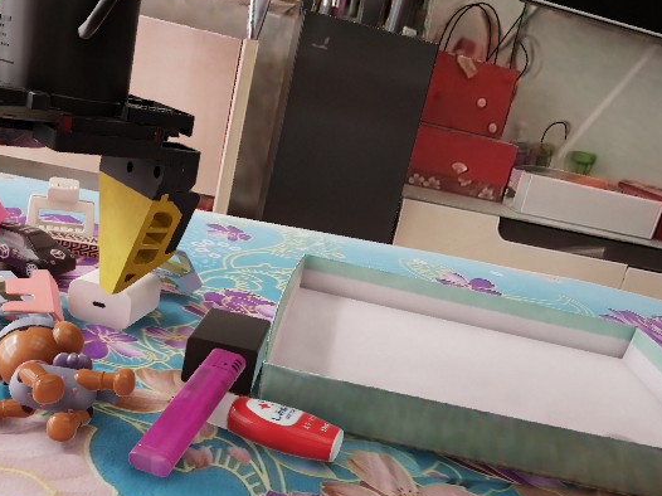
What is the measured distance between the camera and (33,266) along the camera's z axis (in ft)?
1.573

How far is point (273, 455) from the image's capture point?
1.074 ft

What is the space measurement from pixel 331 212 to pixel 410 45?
0.422 meters

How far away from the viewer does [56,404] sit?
30.9 cm

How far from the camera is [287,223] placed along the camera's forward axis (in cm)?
163.3

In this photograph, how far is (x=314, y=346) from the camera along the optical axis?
0.464m

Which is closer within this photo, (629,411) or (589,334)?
(629,411)

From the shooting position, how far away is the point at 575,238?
1846mm

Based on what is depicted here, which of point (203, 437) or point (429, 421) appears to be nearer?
point (203, 437)

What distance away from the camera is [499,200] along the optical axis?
193.4 centimetres

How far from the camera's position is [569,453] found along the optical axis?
0.355 meters

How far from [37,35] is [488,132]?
1.740 metres

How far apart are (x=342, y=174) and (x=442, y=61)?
47.6 centimetres

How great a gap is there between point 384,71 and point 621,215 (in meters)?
0.840

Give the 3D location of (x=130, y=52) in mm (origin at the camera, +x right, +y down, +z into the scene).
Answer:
(-87, -85, 301)

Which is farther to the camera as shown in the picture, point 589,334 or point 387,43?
point 387,43

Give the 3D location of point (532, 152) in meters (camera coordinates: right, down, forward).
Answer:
(0.612, -0.288, 2.055)
